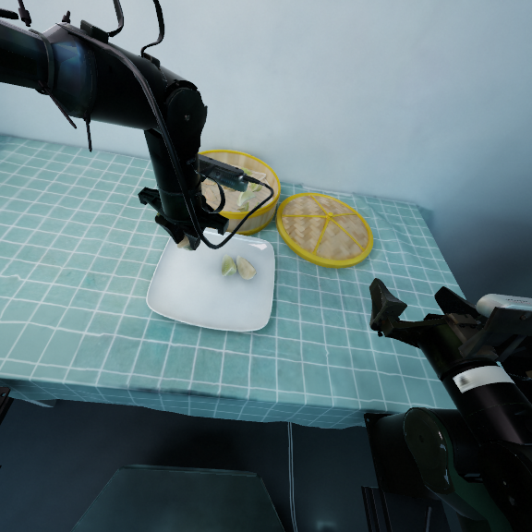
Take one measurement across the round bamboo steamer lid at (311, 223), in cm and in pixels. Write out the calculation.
Physical span ≈ 25.3 cm
Edges: (278, 207), (369, 253)
Span in the image = √((369 - 278)² + (253 - 207)²) = 102 px
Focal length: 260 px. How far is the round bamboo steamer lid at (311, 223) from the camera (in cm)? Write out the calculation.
Depth = focal length · physical span / span in the image = 260 · 25.3 / 102 = 64.5 cm
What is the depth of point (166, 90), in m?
0.228
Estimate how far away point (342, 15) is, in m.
0.486
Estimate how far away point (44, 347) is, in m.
0.407
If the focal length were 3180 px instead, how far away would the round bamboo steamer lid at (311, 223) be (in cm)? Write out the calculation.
Depth = focal length · physical span / span in the image = 3180 · 25.3 / 102 = 788.8 cm
